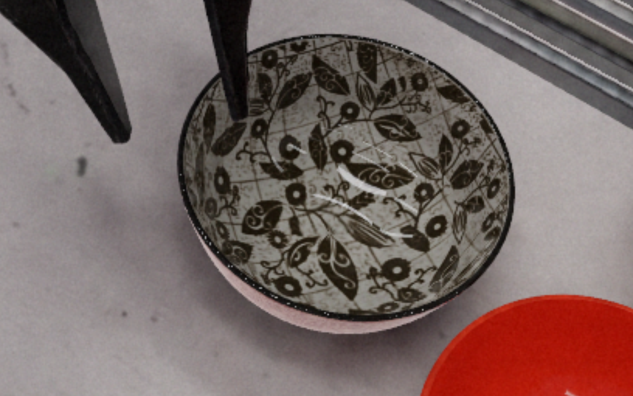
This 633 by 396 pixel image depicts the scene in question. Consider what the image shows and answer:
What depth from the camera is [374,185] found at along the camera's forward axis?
1.656 feet

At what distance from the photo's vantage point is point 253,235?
0.485 metres

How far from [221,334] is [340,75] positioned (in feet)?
0.352

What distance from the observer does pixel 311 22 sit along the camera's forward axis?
56.0cm

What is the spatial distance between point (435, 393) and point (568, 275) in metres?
0.114

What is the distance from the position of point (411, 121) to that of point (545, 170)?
7.1 centimetres

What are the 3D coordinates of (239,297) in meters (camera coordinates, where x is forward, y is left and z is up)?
(0.485, 0.028, -0.037)

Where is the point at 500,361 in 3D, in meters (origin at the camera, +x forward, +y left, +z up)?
(0.447, -0.063, -0.056)

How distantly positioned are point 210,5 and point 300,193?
0.150m

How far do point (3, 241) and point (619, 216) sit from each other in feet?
0.796

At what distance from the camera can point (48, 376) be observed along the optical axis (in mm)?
459

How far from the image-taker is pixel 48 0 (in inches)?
13.77

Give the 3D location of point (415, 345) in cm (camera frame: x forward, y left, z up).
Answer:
(48.5, -3.7, -5.5)

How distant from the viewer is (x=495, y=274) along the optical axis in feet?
1.659

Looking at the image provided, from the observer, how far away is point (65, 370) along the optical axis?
18.15 inches

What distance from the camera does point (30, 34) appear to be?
361mm

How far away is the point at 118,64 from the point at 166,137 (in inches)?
1.59

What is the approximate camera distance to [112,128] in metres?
0.401
